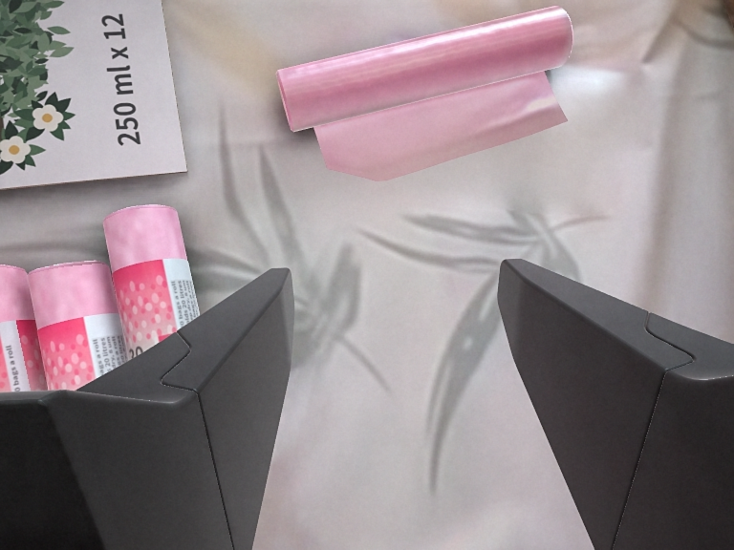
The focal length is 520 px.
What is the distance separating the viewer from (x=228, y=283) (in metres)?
0.212

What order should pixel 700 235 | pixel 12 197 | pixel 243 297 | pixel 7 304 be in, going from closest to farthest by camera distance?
pixel 243 297
pixel 7 304
pixel 12 197
pixel 700 235

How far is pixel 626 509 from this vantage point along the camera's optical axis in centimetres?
7.0

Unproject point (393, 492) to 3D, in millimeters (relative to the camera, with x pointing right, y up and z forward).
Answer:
(10, -86, 206)

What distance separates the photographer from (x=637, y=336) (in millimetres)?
68

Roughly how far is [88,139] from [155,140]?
0.083 feet

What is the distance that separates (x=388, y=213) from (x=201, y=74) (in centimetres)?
10.1

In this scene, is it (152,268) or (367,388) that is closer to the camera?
(152,268)

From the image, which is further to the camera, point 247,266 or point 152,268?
point 247,266

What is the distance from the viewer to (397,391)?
21.2 cm

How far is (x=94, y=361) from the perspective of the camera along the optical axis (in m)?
0.179

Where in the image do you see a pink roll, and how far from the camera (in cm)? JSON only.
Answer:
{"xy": [456, 76], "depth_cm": 21.2}

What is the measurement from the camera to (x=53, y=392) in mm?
36

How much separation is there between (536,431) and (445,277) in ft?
0.241

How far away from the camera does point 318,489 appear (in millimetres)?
204

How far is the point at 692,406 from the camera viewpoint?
0.056 meters

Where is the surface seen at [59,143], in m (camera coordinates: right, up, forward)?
(-0.122, 0.052, 0.207)
